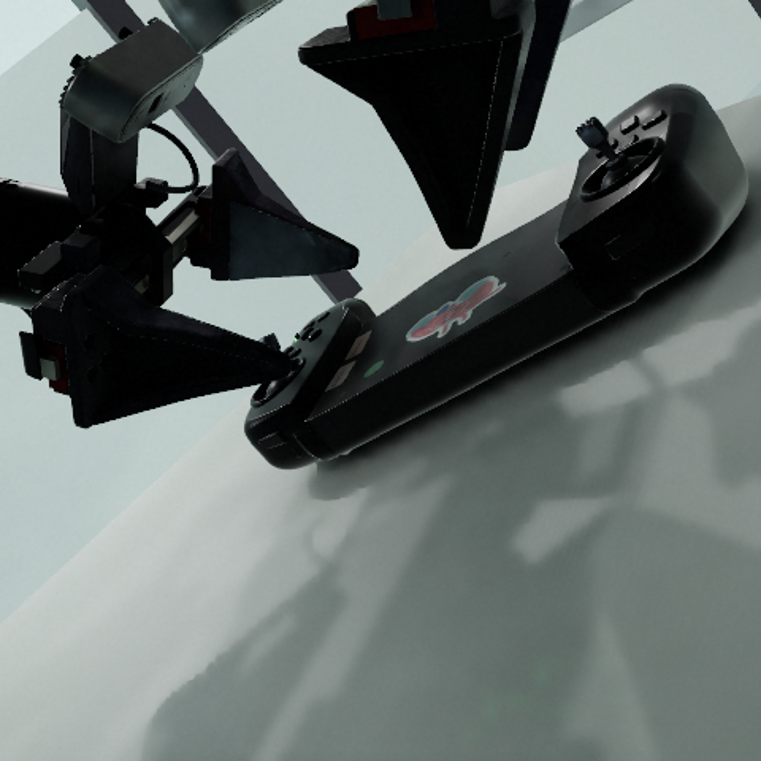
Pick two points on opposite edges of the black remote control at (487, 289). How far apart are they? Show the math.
Real span: about 21.4 cm
Opposite edges: (251, 443), (727, 134)
Apparent span = sqrt((727 - 251)^2 + (443 - 134)^2) = 568 px
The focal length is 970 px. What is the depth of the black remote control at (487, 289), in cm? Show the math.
Depth = focal length * real span / apparent span = 970 * 21.4 / 568 = 36.5 cm
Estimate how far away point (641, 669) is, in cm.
18.9
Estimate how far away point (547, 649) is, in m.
0.21
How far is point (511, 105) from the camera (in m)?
0.27
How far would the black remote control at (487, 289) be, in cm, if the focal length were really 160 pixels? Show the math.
Depth = focal length * real span / apparent span = 160 * 21.4 / 568 = 6.0 cm
